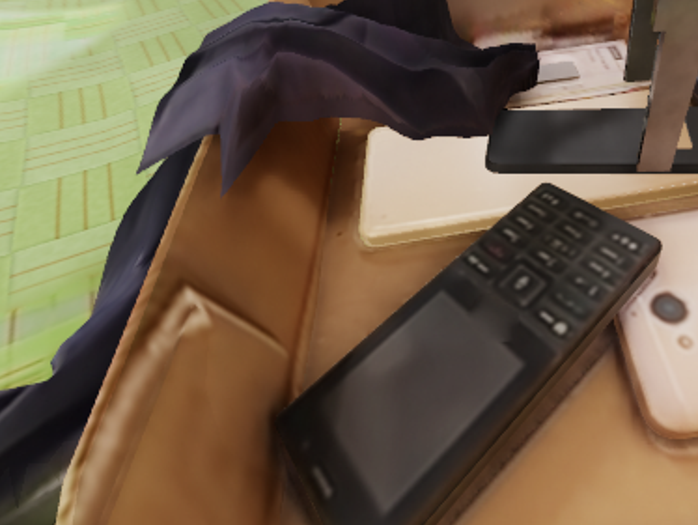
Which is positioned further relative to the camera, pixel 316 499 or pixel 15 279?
pixel 15 279

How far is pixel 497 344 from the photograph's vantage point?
0.126 metres

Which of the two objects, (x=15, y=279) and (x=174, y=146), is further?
(x=15, y=279)

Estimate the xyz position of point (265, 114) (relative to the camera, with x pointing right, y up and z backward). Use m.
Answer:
(-0.021, 0.049, -0.160)

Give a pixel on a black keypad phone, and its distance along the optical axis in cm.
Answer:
(551, 256), 13.6 cm

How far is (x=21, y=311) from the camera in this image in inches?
9.37

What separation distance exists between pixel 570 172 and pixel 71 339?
0.188 m

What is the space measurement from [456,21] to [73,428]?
264mm

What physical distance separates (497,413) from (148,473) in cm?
8.1

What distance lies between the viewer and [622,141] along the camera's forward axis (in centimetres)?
16.8

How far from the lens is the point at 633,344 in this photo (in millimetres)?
117

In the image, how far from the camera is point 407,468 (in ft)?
0.387

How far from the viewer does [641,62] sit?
0.165 meters

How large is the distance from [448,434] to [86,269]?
19.7 centimetres

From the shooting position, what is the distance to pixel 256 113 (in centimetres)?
15.3

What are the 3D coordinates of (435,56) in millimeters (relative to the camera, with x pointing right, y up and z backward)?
(47, 99, -202)

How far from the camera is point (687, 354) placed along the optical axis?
108 millimetres

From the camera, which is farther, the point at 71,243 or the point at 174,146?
the point at 71,243
